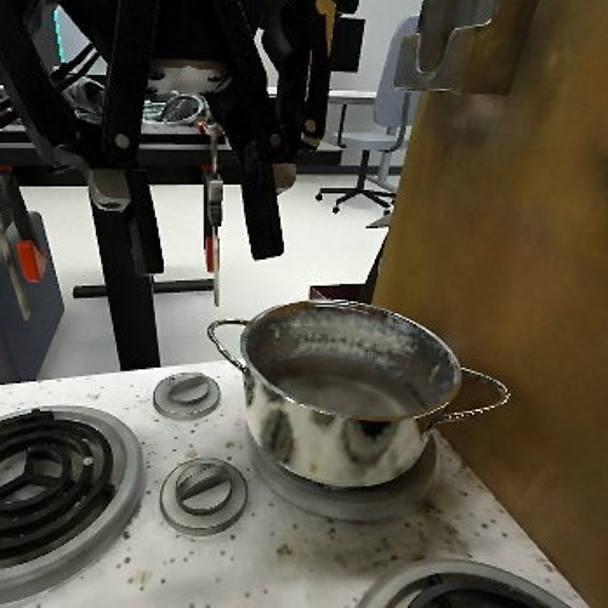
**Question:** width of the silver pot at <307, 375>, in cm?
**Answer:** 13.5cm.

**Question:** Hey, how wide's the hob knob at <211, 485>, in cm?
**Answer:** 3.3cm.

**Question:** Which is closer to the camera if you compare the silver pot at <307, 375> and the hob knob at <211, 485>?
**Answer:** The hob knob.

